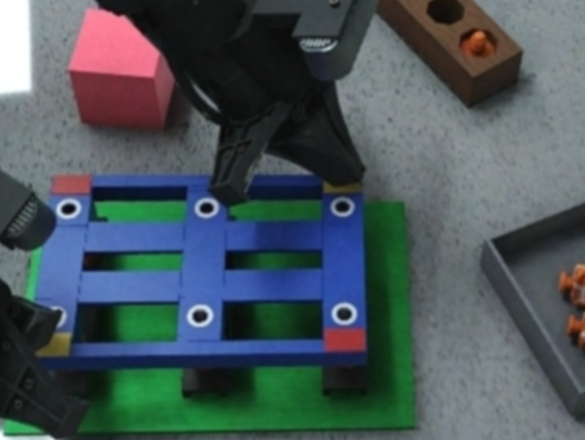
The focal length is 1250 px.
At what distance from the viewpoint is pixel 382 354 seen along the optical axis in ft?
2.651

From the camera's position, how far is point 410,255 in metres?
0.854

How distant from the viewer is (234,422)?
2.574 feet

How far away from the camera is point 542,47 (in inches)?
37.71

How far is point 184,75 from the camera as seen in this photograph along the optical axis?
71.5cm

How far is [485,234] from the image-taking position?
86.2 centimetres

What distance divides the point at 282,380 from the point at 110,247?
0.445 ft

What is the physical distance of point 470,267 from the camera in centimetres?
84.8

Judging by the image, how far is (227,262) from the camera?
2.745ft

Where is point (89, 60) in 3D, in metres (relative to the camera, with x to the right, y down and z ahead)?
(-0.140, -0.110, 0.877)

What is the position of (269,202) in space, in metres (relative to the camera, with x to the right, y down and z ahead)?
(-0.016, -0.012, 0.876)

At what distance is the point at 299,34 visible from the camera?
2.203 ft

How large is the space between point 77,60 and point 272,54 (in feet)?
0.725

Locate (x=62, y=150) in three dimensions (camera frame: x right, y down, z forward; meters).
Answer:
(-0.163, -0.050, 0.910)

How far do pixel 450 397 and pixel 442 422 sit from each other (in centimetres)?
1.8
